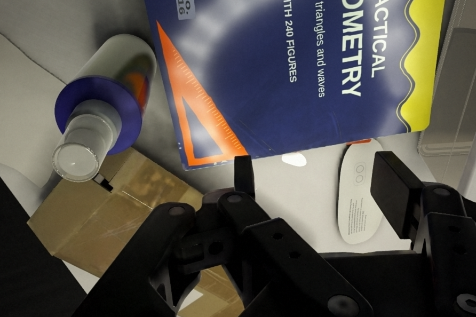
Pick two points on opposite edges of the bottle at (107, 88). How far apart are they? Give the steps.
Actual size ≈ 4.6 cm
Endpoints: (76, 74), (146, 107)
Size in pixels = sqrt((146 - 76)^2 + (107 - 74)^2) = 77 px
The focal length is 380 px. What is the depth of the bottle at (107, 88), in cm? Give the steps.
Depth = focal length * actual size / size in pixels = 380 * 4.6 / 77 = 22.7 cm
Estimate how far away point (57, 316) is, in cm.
148.9
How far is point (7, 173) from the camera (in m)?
0.391
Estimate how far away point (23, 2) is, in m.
0.316
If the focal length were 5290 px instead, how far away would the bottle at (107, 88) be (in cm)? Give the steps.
Depth = focal length * actual size / size in pixels = 5290 * 4.6 / 77 = 316.0 cm
